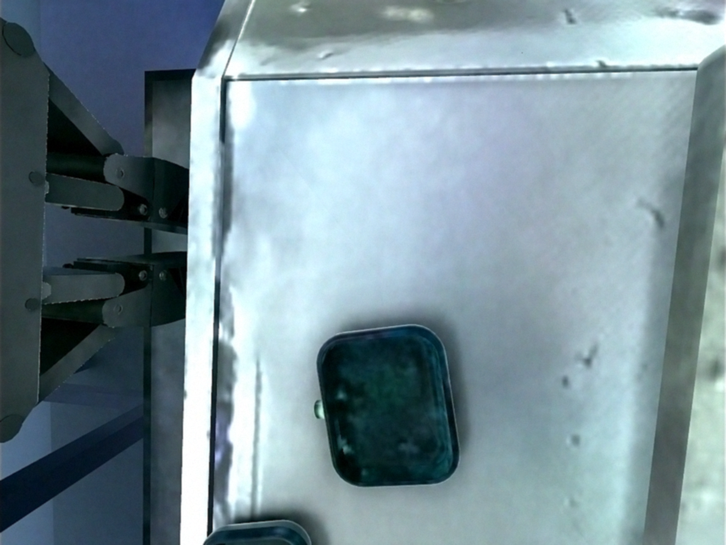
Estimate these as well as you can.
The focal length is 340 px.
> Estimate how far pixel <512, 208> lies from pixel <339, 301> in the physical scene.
approx. 59 mm
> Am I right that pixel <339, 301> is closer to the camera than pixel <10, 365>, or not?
no
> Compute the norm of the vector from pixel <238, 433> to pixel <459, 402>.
approx. 76 mm
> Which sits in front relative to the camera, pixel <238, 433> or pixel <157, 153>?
pixel <238, 433>
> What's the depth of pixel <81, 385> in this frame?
approx. 741 mm
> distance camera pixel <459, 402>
approx. 104 mm
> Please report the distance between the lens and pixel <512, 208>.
approx. 98 mm
